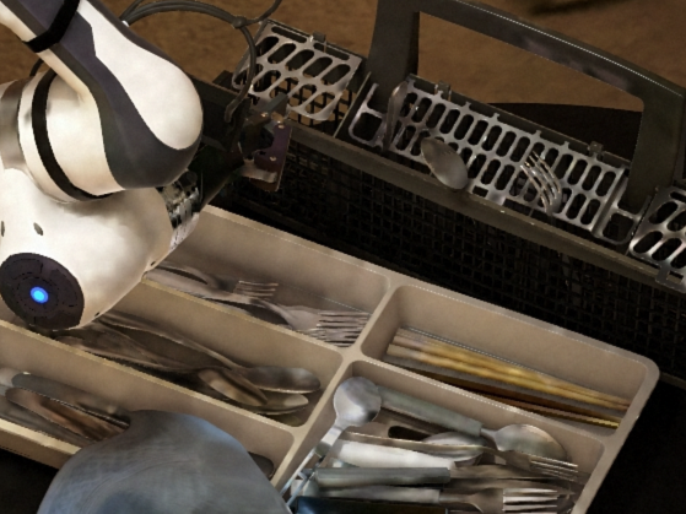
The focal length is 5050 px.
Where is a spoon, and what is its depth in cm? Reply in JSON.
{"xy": [395, 400], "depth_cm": 389.3}
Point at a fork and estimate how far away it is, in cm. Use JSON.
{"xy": [487, 504], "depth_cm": 381.7}
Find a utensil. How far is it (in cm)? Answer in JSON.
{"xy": [76, 418], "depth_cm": 387.6}
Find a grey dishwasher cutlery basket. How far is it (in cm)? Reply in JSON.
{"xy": [649, 244], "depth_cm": 392.7}
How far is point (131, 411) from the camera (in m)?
3.844
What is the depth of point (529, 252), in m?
3.913
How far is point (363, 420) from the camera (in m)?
3.875
